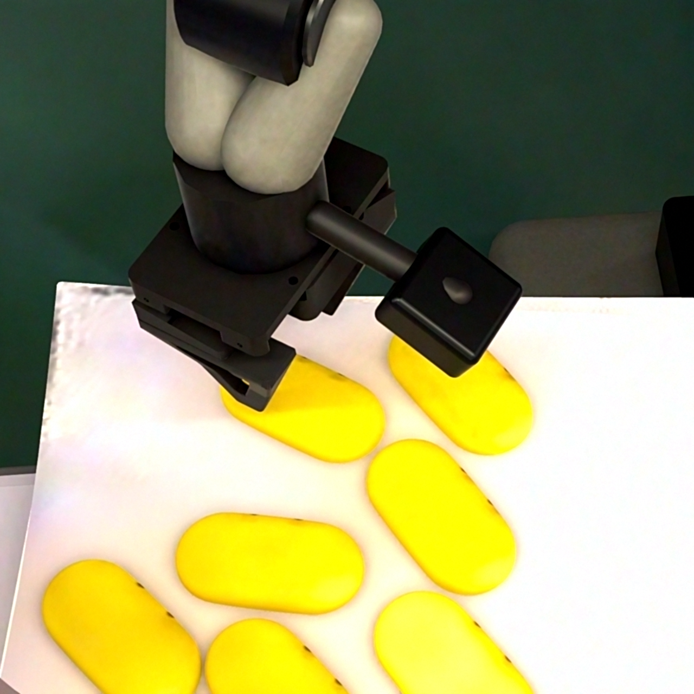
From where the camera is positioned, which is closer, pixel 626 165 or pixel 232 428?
pixel 232 428

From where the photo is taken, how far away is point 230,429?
0.709m

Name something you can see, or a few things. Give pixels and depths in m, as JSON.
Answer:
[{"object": "yellow insert", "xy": [327, 554], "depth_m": 0.657}]

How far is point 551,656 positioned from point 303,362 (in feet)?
0.580

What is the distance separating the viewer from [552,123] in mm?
1882

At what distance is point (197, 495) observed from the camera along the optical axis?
690 millimetres

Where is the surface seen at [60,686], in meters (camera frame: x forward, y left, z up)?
(0.642, 0.119, -0.141)

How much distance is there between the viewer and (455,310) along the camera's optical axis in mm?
582

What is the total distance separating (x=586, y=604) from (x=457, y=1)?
4.824 feet

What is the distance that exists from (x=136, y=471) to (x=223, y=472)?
0.130 ft

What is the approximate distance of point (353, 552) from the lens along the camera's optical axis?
0.660m

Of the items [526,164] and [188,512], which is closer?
[188,512]

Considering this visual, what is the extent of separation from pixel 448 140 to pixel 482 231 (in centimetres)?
14.6

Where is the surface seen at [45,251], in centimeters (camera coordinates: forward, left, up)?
(181.8, 35.4, 11.2)

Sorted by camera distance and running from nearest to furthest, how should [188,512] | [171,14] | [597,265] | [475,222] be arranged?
[171,14] < [188,512] < [597,265] < [475,222]

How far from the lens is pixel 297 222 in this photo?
1.940ft

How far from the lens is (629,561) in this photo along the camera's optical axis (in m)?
0.660

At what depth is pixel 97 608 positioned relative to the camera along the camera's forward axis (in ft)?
2.128
